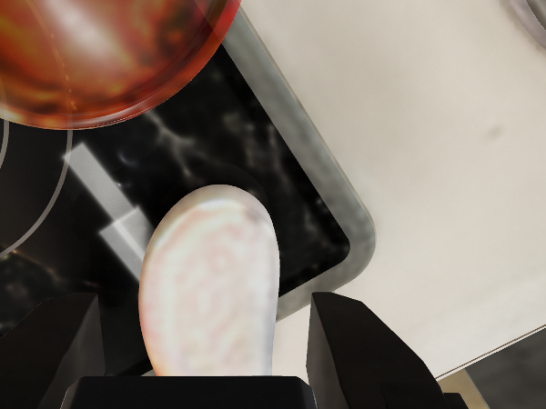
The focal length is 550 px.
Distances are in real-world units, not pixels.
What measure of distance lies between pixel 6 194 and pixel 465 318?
12.9cm

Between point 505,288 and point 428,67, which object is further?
point 505,288

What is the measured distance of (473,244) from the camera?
0.152 metres

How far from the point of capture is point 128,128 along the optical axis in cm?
12.8

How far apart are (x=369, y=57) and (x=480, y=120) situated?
0.032 m

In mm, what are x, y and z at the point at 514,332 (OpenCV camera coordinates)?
(69, 37, 164)

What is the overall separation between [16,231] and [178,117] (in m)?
0.052

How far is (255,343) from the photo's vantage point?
0.445ft

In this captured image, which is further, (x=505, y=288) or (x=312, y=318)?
(x=505, y=288)

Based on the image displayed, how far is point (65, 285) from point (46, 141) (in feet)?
0.130

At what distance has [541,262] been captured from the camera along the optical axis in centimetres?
15.6

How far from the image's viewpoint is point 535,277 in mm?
157

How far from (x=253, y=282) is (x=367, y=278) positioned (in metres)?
0.038

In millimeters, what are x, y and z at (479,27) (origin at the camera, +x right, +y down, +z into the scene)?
(46, -40, 131)

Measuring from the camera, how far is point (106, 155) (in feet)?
0.425

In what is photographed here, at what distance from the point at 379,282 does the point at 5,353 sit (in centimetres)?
9.7

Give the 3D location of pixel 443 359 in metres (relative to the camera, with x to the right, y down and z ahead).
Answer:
(0.050, 0.046, 0.165)

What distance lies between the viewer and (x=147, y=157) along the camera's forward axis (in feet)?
0.429

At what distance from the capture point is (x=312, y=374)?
127 mm

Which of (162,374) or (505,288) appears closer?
(162,374)

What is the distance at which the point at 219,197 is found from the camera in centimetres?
12.2
